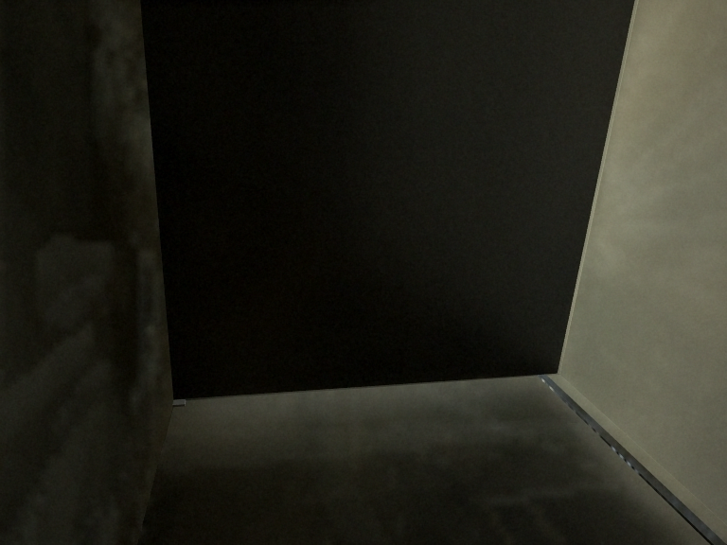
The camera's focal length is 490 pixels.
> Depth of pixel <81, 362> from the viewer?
Around 13.0 inches
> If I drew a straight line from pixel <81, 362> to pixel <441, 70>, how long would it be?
Around 20.1 inches
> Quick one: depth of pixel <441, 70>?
Around 24.2 inches
